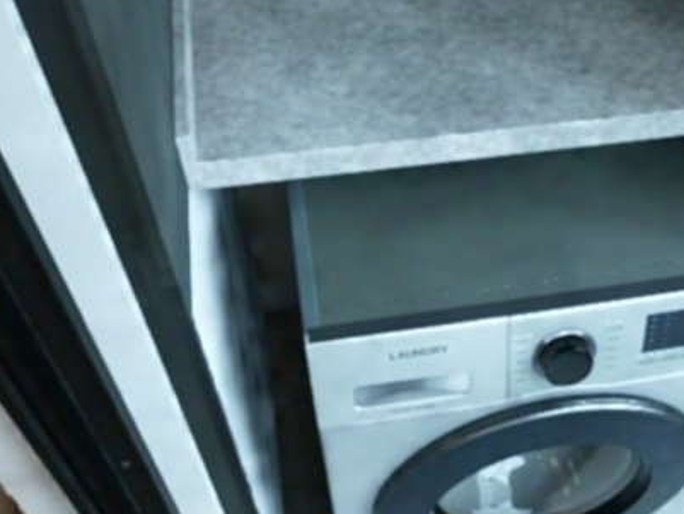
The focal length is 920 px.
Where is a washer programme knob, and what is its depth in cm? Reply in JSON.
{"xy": [570, 356], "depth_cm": 106.4}
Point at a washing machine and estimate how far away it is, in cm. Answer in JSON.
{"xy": [526, 480], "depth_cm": 130.2}
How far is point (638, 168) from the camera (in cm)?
119.6
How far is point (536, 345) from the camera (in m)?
1.077
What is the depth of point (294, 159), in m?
1.045
